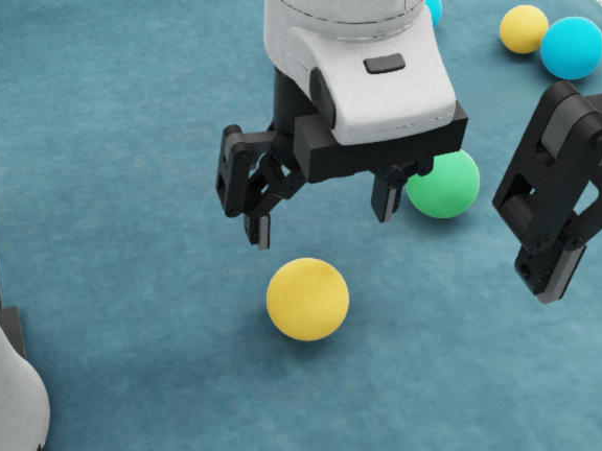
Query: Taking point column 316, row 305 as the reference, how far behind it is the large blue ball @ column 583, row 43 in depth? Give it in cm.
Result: 22.6 cm
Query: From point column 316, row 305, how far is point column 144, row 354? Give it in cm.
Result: 13.6 cm
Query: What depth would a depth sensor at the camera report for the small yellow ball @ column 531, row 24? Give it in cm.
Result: 88.2 cm
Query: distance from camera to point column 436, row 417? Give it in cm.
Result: 62.7 cm
